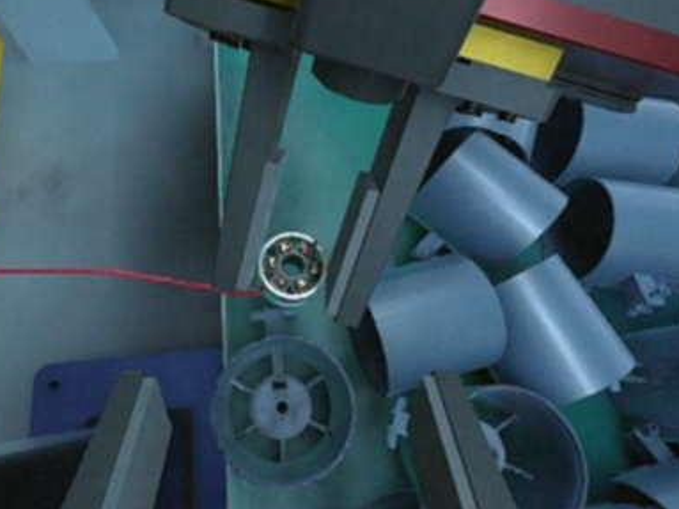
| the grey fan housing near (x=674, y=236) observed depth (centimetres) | 20.7 |
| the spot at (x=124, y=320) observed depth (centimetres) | 83.5 |
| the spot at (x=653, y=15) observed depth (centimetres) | 8.4 |
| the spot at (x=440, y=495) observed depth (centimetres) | 10.3 |
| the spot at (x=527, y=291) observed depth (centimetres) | 18.5 |
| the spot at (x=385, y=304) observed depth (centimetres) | 17.2 |
